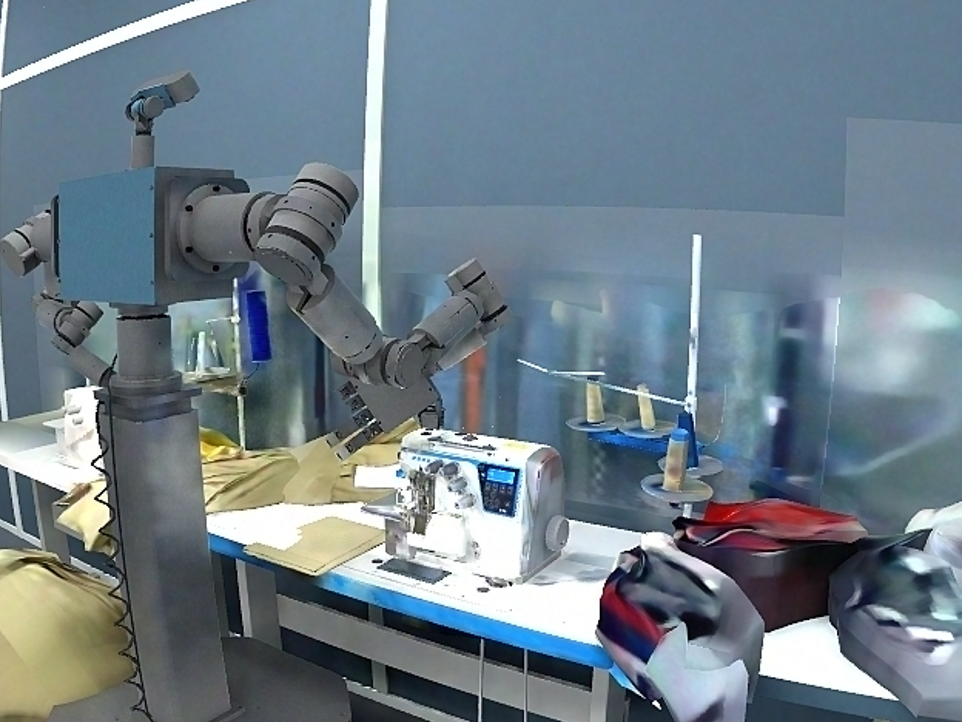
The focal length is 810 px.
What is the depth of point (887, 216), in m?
1.44
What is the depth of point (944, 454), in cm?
146.6
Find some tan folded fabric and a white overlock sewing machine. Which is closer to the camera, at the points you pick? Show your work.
Tan folded fabric: at (306, 543), depth ≈ 158.4 cm
White overlock sewing machine: at (518, 471), depth ≈ 143.9 cm
Depths: 143.9 < 158.4
Closer to the camera: white overlock sewing machine
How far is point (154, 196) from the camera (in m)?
1.11
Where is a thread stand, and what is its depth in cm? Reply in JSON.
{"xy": [580, 421], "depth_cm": 173.6}
